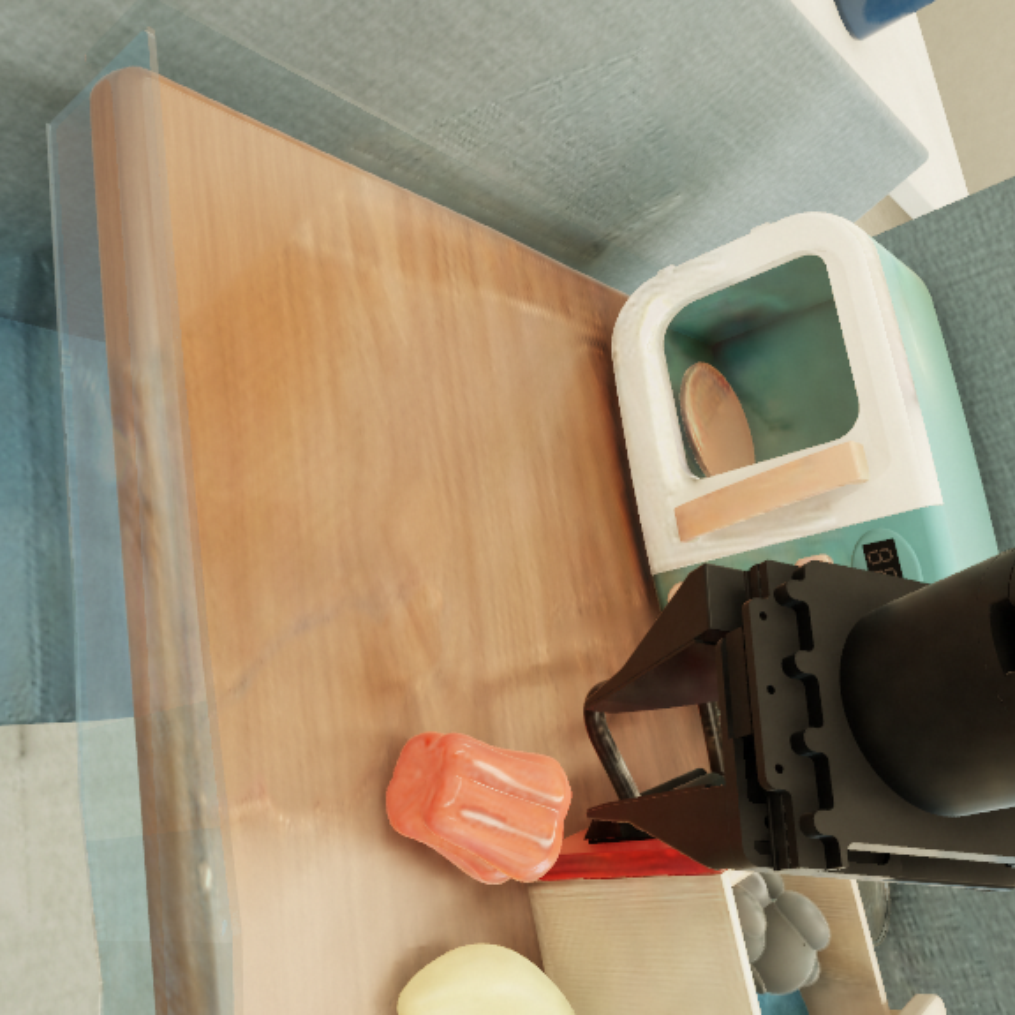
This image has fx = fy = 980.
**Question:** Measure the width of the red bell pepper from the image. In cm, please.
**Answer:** 6 centimetres

